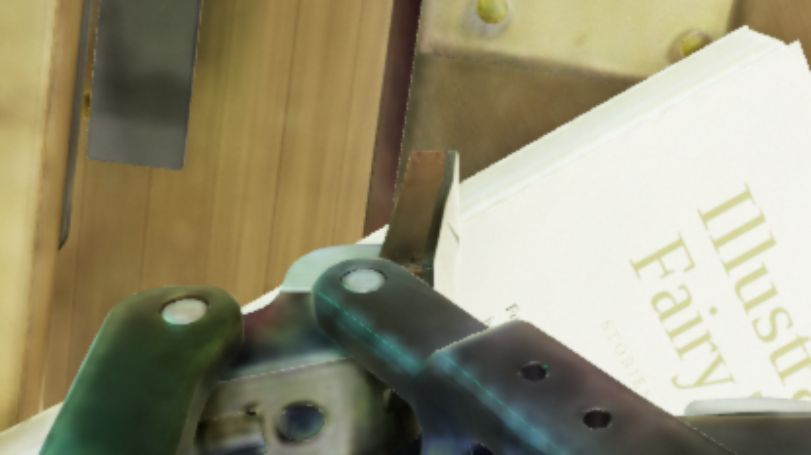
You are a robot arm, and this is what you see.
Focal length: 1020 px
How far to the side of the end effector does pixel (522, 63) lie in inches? left 1.3 inches
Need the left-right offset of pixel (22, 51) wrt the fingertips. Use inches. left 5.5 inches
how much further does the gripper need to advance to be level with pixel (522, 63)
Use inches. roughly 2.1 inches
